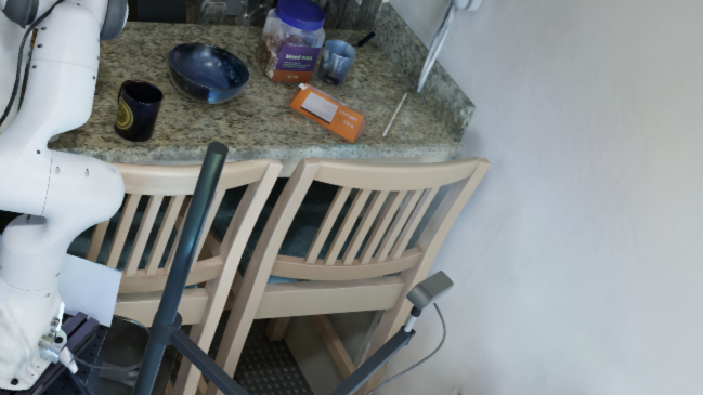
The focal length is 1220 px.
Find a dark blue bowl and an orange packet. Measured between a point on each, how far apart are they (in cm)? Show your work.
Dark blue bowl: pixel (191, 63), depth ≈ 276.8 cm
Orange packet: pixel (322, 106), depth ≈ 277.2 cm
Offset in the image plane ≈ 31.2 cm
Depth offset = 277.2 − 276.8 = 0.4 cm
Total distance = √(offset in the image plane² + depth offset²) = √(31.2² + 0.4²) = 31.2 cm
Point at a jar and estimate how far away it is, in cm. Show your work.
Location: (296, 50)
Edges: (258, 39), (317, 59)
Size in the image = √((317 − 258)² + (59 − 39)²) = 62 px
Physical size ≈ 14.9 cm
Distance = focal length × physical size ÷ size in the image = 1220 × 14.9 ÷ 62 = 293.2 cm
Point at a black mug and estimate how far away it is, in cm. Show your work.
Location: (144, 104)
Edges: (129, 140), (144, 81)
Size in the image = √((144 − 129)² + (140 − 81)²) = 61 px
Physical size ≈ 12.6 cm
Distance = focal length × physical size ÷ size in the image = 1220 × 12.6 ÷ 61 = 252.0 cm
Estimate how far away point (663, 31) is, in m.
2.316
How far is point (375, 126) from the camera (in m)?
2.832
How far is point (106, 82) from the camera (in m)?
2.649
